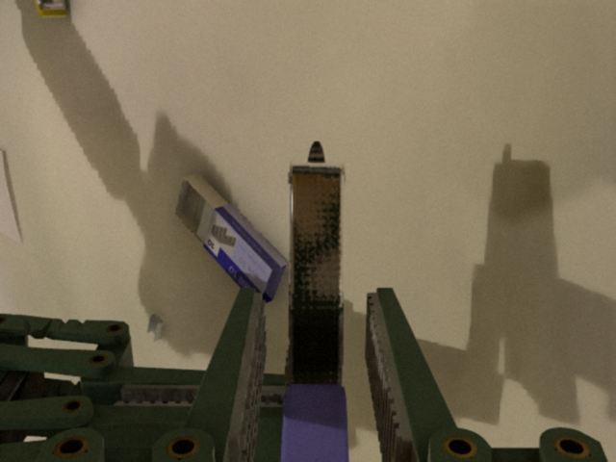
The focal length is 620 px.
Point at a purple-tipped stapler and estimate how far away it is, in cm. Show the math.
Location: (321, 247)
Edge pixels: (288, 301), (343, 301)
Apparent size = 343 − 288 = 55 px
Real size ≈ 1.5 cm
Distance from the camera = focal length × real size / apparent size = 620 × 1.5 / 55 = 16.9 cm
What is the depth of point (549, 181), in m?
0.21
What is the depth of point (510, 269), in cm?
23.1
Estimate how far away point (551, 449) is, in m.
0.11
